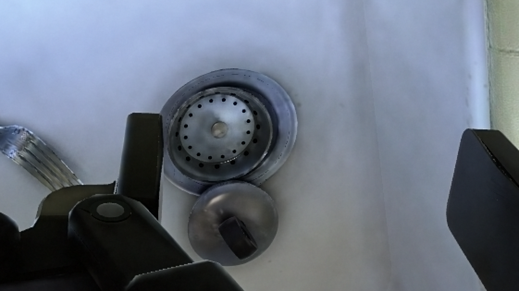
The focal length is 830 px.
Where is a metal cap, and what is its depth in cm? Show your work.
Location: (252, 225)
Edge pixels: (192, 209), (274, 238)
Apparent size = √((274 − 192)² + (238 − 209)²) = 87 px
Physical size ≈ 7.4 cm
Distance = focal length × physical size / apparent size = 830 × 7.4 / 87 = 70.6 cm
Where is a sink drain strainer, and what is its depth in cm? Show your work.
Location: (220, 124)
Edge pixels: (167, 134), (271, 134)
Apparent size = 271 − 167 = 104 px
Physical size ≈ 8.3 cm
Distance = focal length × physical size / apparent size = 830 × 8.3 / 104 = 66.2 cm
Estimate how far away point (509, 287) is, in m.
0.139
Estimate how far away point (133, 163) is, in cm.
13.9
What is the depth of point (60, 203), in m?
0.131
